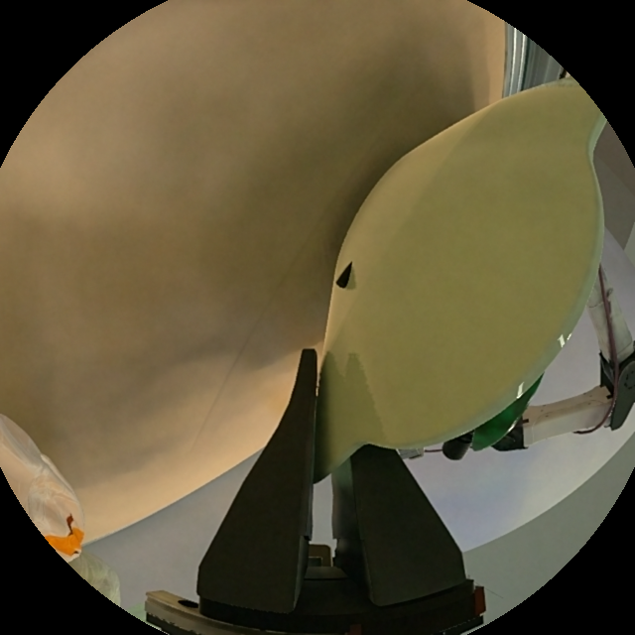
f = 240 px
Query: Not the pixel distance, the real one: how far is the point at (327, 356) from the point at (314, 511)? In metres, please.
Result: 0.679
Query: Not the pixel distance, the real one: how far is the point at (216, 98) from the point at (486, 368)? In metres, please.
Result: 0.059
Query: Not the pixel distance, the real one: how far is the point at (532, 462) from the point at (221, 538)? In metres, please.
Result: 0.858
